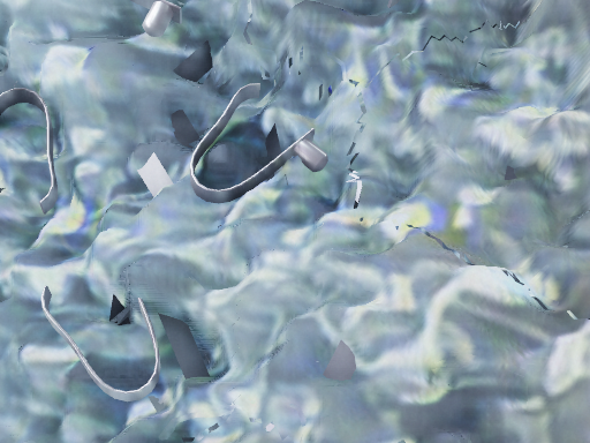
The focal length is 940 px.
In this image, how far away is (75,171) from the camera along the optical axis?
0.247 m

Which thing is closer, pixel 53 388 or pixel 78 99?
pixel 53 388

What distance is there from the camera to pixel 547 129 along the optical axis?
0.229 m

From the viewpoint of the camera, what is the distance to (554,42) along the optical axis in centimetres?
24.8

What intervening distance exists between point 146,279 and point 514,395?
0.290ft

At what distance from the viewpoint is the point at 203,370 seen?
0.225 m

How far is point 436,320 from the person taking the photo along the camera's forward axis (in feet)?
0.686

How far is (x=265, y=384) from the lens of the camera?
0.211 m

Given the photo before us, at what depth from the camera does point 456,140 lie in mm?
239

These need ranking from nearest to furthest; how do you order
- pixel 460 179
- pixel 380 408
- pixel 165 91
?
pixel 380 408
pixel 460 179
pixel 165 91

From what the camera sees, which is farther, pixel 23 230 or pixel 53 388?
pixel 23 230

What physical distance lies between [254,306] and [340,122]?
0.053 metres

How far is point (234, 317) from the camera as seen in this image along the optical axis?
0.222 metres

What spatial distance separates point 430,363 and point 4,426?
101 mm

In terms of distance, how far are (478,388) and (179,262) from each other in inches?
2.98

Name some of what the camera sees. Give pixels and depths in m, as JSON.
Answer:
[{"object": "curved metal clip", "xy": [8, 100], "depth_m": 0.249}]

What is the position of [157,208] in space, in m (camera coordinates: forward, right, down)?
(0.230, -0.034, -0.003)

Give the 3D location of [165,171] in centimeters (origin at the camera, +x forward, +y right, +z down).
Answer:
(24.3, -3.3, -1.3)
